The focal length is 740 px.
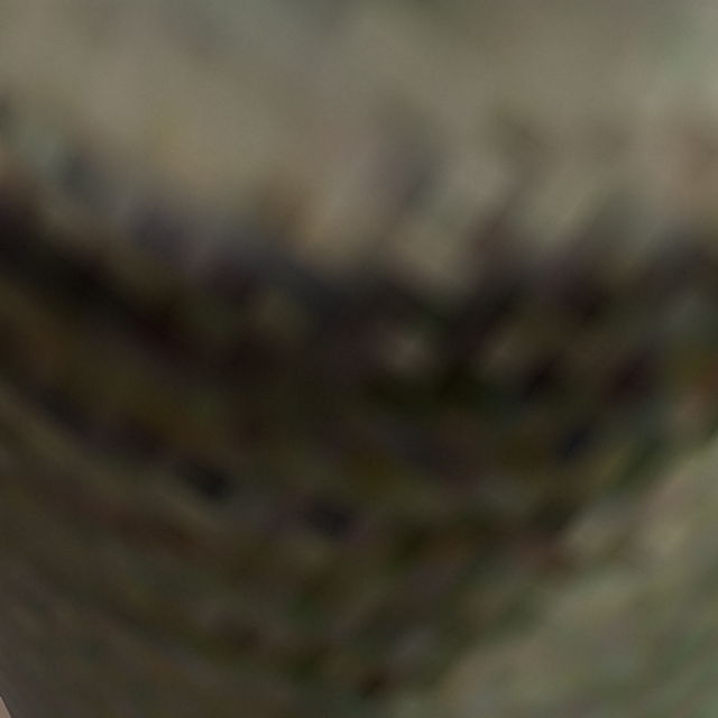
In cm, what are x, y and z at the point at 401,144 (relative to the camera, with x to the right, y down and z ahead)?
(0.2, -0.8, 2.7)

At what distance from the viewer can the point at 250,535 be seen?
0.04m

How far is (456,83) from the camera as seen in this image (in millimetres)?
26

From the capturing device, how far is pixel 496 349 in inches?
1.20

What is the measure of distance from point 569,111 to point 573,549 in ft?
0.07

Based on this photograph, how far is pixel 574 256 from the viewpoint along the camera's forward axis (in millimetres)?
29

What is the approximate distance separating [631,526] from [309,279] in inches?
0.76

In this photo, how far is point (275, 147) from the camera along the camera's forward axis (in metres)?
0.03

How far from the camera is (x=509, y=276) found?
2.9 cm

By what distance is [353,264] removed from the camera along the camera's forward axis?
0.095ft

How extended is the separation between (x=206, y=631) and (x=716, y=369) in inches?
1.09

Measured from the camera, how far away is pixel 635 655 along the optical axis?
0.127 ft

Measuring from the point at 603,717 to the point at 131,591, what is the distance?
2.6cm

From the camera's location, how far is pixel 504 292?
3.0 cm

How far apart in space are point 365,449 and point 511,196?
12 mm

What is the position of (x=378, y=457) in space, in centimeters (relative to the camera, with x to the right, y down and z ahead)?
(0.1, 0.4, 3.3)

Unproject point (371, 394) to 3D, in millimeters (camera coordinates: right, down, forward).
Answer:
(1, 1, 31)
